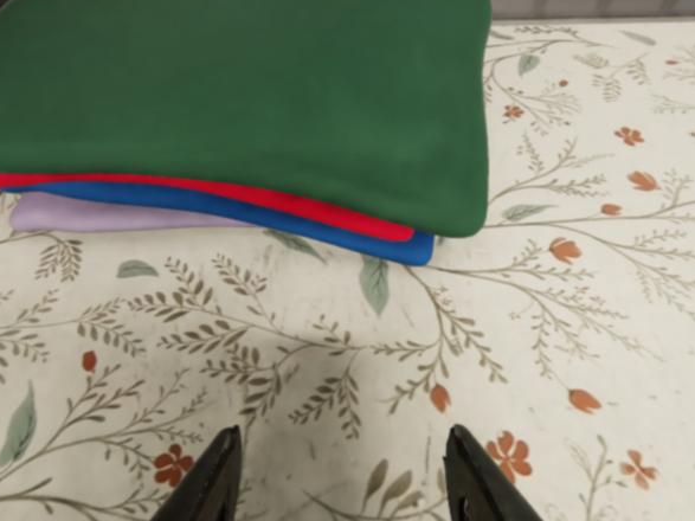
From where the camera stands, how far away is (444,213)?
6.22 inches

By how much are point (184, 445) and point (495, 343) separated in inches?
5.39

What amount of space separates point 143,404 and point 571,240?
0.218 meters

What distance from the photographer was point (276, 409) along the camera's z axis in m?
0.152

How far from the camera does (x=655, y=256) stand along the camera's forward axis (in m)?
0.186

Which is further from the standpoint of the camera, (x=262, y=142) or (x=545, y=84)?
(x=545, y=84)

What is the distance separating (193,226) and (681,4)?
0.449m

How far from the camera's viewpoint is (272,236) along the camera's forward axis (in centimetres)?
20.0

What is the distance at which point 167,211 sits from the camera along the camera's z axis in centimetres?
19.3

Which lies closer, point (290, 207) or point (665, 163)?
point (290, 207)

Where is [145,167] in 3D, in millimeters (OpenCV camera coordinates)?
(-87, -40, 155)

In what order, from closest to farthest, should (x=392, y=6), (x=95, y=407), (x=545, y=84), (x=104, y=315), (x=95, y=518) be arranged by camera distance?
(x=95, y=518) → (x=95, y=407) → (x=104, y=315) → (x=392, y=6) → (x=545, y=84)

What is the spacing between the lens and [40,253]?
0.648 feet

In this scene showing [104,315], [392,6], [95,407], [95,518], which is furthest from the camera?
[392,6]

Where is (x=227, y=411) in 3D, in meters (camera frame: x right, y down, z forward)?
(-0.050, 0.063, 0.152)

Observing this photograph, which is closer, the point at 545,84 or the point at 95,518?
the point at 95,518

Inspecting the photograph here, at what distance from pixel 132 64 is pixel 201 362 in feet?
0.508

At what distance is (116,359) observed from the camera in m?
0.165

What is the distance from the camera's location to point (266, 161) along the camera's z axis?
15.2 cm

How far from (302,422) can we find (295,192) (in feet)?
0.312

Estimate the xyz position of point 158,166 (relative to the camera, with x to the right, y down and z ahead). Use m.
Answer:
(-0.081, -0.040, 0.154)

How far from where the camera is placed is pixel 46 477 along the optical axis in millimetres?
140

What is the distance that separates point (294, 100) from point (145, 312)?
4.90 inches
